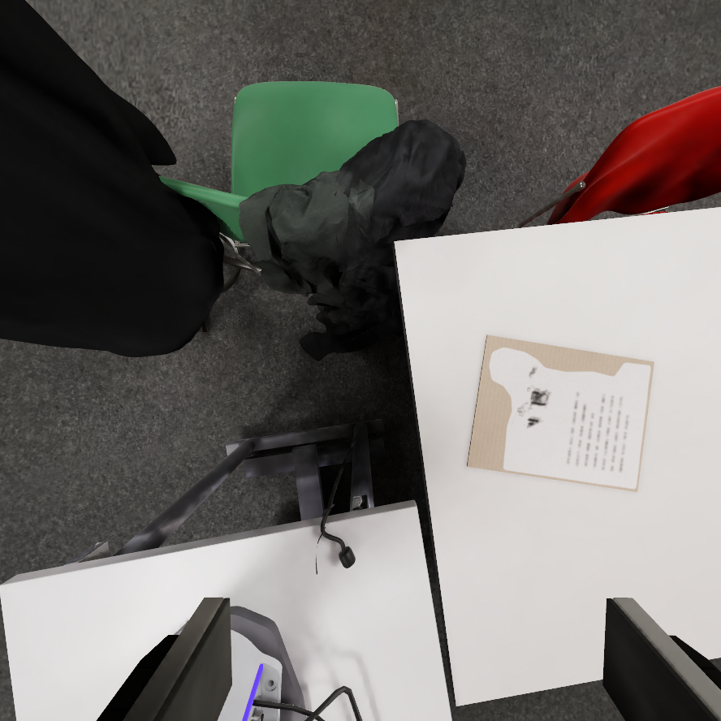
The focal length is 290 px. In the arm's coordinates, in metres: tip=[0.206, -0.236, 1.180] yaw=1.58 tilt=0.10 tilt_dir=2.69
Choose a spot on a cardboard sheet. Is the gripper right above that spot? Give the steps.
Cardboard sheet: pixel (520, 414)
Spot straight below the gripper: (368, 372)
Error right in the image: about 0.240 m
Error up in the image: about -0.029 m
Image right, in the arm's axes = (cos(yaw), sin(yaw)) = (cos(1.58), sin(1.58)) = (-0.009, 1.000)
Image up, in the arm's axes = (-sin(yaw), cos(yaw)) = (-1.000, -0.009)
Move = error right * image right + error up * image up = 0.240 * (-0.009, 1.000) + (-0.029) * (-1.000, -0.009) = (0.027, 0.240) m
Goal = tip + move = (0.206, -0.236) + (0.027, 0.240) = (0.233, 0.004) m
Distance to move = sqrt(0.027^2 + 0.240^2) = 0.242 m
Lined up (within 0.02 m)? 0.242 >= 0.02, so no
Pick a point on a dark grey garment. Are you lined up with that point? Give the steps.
Dark grey garment: pixel (308, 241)
Spot straight below the gripper: (368, 372)
Error right in the image: about -0.099 m
Error up in the image: about 0.239 m
Image right, in the arm's axes = (cos(yaw), sin(yaw)) = (cos(1.58), sin(1.58)) = (-0.009, 1.000)
Image up, in the arm's axes = (-sin(yaw), cos(yaw)) = (-1.000, -0.009)
Move = error right * image right + error up * image up = -0.099 * (-0.009, 1.000) + 0.239 * (-1.000, -0.009) = (-0.238, -0.101) m
Goal = tip + move = (0.206, -0.236) + (-0.238, -0.101) = (-0.032, -0.337) m
Distance to move = sqrt((-0.238)^2 + (-0.101)^2) = 0.259 m
Lined up (within 0.02 m)? 0.259 >= 0.02, so no
